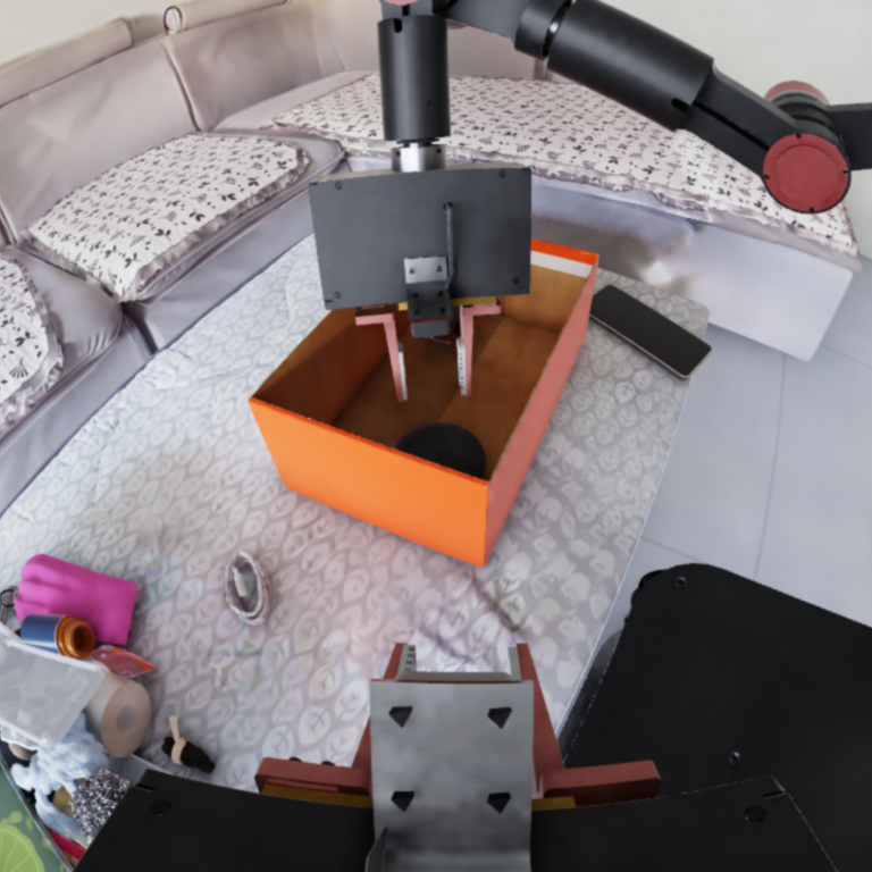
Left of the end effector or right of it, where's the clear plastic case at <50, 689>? left
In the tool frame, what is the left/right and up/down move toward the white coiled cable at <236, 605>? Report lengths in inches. left: 6.8 inches, down: 3.1 inches
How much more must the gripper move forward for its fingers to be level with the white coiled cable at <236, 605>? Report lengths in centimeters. 17.2 centimeters
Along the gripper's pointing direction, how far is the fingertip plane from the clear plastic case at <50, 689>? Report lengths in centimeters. 6.2 centimeters
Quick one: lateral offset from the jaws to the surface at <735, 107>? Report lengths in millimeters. right: 164 millimeters
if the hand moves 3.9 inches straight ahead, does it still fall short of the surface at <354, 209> yep
